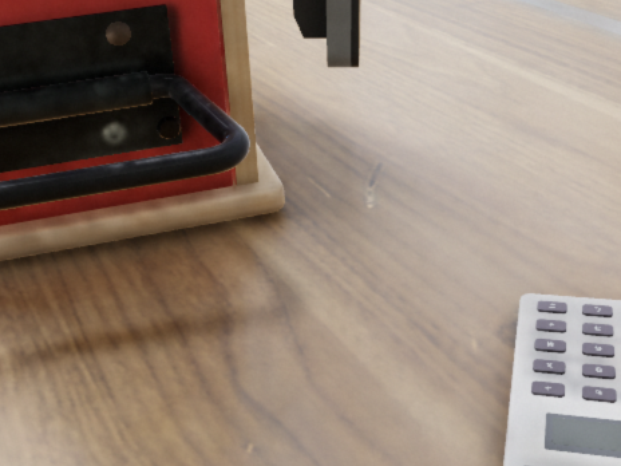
The distance from the camera to the spot at column 311, row 375 comes out to 26.9 cm.
The distance from the camera to the calculator @ column 586, row 374 comes out to 25.0 cm.
The distance from the camera to the spot at column 556, row 115 comes out to 41.9 cm.
The distance from the camera to the spot at column 606, row 386 comes out to 24.6 cm.
The distance from the camera to the spot at column 316, row 410 comes out to 25.6 cm.
The distance from the camera to the spot at column 356, row 6 comes out to 19.9 cm.
